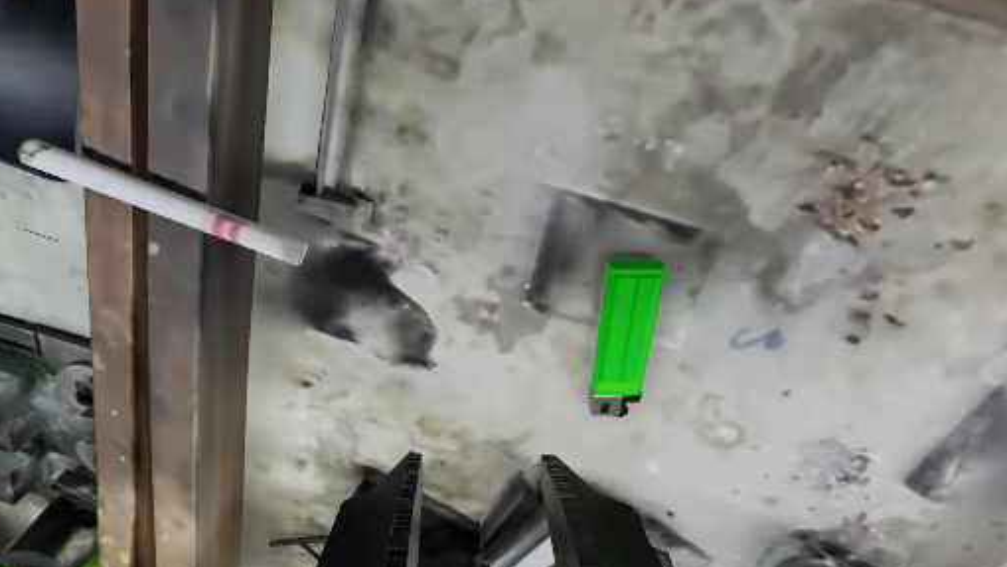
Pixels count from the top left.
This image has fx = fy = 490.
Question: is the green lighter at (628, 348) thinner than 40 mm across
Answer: yes

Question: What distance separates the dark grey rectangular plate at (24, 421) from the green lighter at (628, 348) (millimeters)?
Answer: 310 mm

